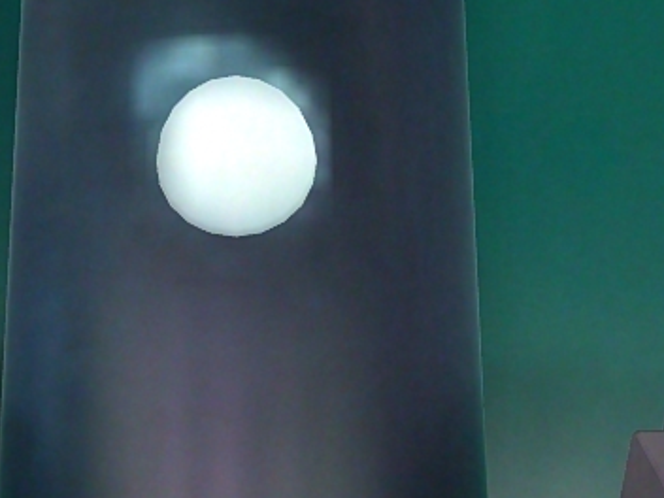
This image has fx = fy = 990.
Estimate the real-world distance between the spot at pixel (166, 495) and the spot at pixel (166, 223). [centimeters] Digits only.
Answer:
2.1
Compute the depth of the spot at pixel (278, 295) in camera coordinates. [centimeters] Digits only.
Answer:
7.9
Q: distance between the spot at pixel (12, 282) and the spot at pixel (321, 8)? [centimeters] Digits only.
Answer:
3.8
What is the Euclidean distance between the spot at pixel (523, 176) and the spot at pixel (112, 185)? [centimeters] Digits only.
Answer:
7.4
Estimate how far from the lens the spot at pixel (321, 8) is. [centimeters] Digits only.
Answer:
8.4
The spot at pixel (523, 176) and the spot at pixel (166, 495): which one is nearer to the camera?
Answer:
spot at pixel (166, 495)
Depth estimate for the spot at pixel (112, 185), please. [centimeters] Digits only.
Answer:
8.2
